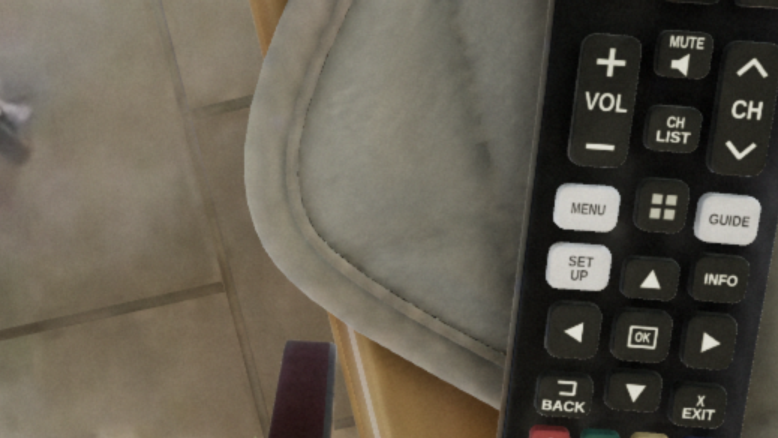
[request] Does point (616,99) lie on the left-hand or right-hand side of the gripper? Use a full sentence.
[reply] Measured against the claw, point (616,99) lies right.
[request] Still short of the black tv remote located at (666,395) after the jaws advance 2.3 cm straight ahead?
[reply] Yes
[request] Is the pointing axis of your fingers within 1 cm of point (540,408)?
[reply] No
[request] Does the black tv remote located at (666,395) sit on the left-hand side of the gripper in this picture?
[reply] No
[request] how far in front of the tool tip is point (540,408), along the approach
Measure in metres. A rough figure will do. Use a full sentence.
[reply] The gripper's remaining advance to be level with point (540,408) is 0.04 m.
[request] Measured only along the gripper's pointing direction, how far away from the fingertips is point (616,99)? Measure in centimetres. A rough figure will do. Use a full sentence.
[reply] Looking down the gripper's axis, the fingertips are behind point (616,99) by 5 cm.
